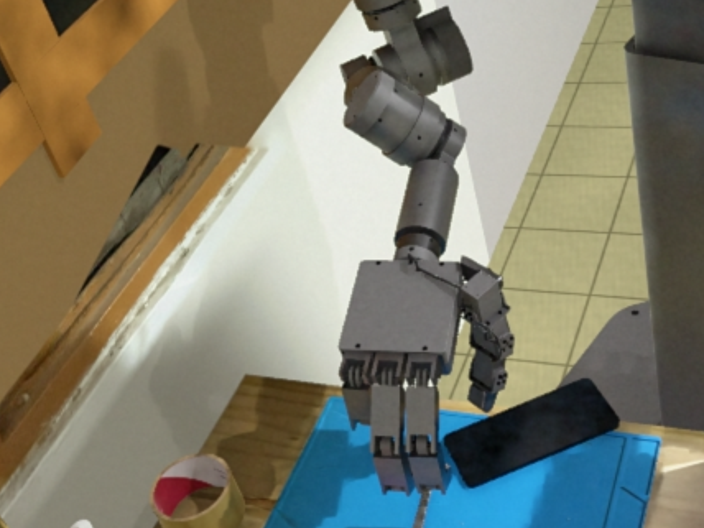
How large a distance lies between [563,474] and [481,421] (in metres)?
0.10

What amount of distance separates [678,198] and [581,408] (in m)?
0.29

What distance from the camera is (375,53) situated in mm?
1300

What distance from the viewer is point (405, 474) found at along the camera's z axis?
933 mm

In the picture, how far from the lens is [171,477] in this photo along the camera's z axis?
1099 mm

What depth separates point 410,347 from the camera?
92.4 centimetres

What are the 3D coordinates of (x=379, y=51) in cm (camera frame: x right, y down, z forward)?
(3.2, -25.3, 130.0)

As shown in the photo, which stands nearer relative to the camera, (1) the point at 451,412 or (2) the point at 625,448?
(2) the point at 625,448

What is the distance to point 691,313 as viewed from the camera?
4.290ft

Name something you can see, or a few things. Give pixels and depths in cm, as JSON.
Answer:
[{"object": "black phone screen", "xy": [545, 430], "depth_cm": 106.4}]

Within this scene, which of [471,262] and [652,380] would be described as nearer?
[471,262]

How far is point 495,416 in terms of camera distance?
3.582 ft

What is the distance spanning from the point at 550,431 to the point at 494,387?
4.01 inches

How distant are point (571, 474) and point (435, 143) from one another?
340mm

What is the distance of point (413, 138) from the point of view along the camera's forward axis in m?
1.06

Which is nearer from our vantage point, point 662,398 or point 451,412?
point 451,412

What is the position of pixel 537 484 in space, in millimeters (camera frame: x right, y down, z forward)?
(173, 206, 1025)

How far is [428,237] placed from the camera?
1.00 m
